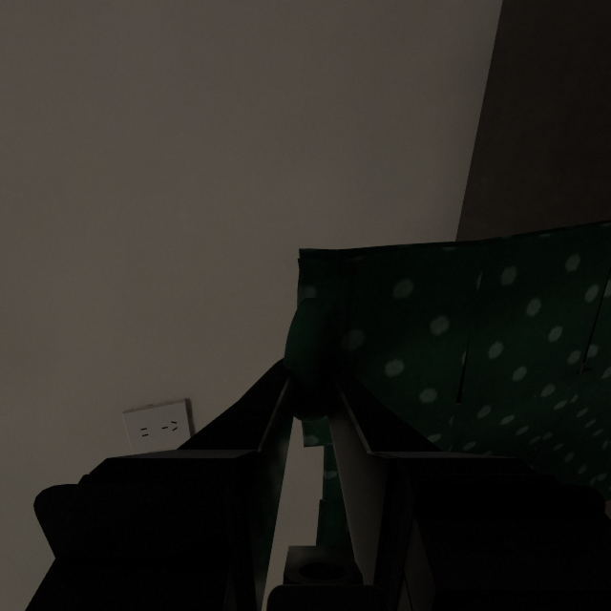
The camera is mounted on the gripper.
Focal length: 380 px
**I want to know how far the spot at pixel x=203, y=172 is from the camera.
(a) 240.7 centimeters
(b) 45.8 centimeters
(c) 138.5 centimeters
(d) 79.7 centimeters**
b

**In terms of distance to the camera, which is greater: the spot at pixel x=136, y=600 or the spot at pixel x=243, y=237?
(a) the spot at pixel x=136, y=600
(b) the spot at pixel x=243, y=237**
b

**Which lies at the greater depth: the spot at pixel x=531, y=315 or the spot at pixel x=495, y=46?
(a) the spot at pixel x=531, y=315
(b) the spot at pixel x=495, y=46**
b

